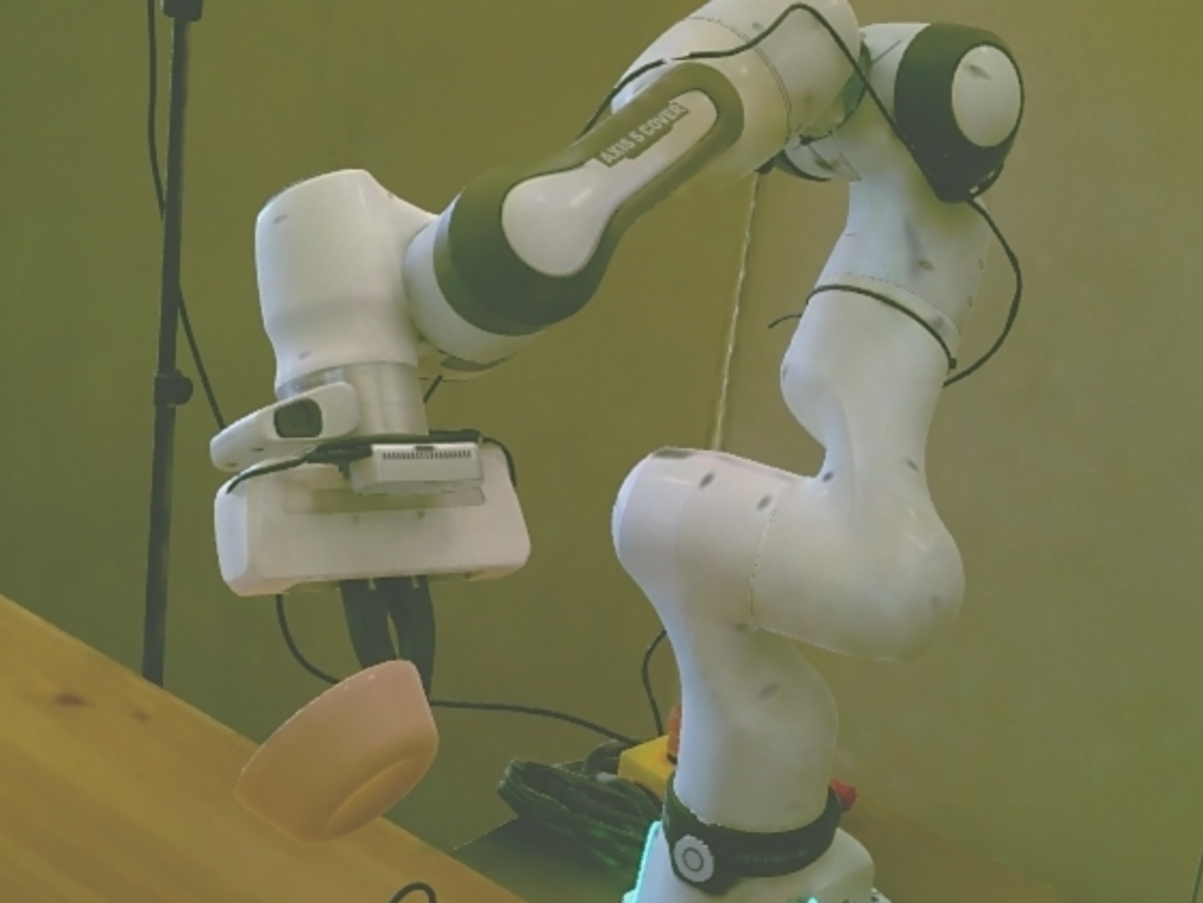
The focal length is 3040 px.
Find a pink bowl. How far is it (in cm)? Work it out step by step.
Position in the image: (369, 713)
Endpoints: (265, 819), (426, 698)
Size in pixels = sqrt((426 - 265)^2 + (819 - 698)^2) = 201 px
True size ≈ 11.5 cm
Distance = focal length * true size / size in pixels = 3040 * 11.5 / 201 = 173.9 cm
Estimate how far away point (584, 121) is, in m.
2.601
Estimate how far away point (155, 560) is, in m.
2.410
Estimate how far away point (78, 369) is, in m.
2.797
